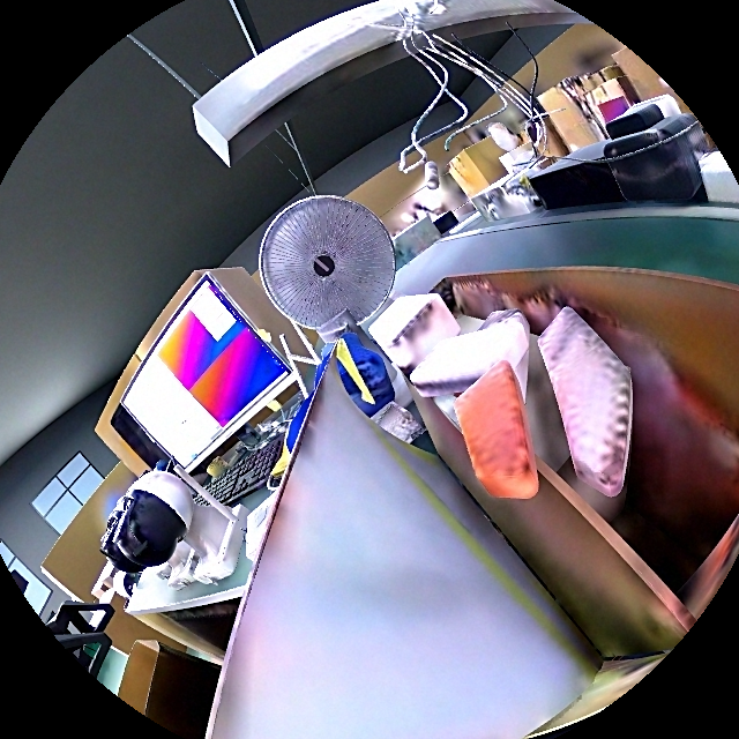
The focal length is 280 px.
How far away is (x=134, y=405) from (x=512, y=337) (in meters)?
0.85

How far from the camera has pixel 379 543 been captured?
6.4cm

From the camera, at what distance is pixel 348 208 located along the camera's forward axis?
29.2 centimetres

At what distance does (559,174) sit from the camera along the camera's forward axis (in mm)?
457

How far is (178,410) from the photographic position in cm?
58.9

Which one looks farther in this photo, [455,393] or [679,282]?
[455,393]

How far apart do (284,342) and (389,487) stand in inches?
15.53

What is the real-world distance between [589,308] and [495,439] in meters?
0.08

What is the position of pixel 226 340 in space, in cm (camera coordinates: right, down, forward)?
(-29.2, -6.0, 53.1)

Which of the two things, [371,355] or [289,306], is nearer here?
[371,355]

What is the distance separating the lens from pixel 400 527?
7.6 cm

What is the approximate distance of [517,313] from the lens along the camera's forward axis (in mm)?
136

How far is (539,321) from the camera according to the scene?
0.13m

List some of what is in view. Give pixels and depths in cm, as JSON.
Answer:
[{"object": "monitor", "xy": [213, 385], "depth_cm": 56.6}, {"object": "open box", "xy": [422, 587], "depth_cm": 5.3}, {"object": "orange-red block", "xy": [506, 419], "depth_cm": 7.1}]

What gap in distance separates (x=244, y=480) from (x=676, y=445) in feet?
2.01

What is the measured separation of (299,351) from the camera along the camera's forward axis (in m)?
1.04

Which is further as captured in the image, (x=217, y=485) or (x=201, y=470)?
(x=201, y=470)

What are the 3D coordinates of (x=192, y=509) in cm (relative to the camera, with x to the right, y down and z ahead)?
(-26.3, 20.8, 33.0)
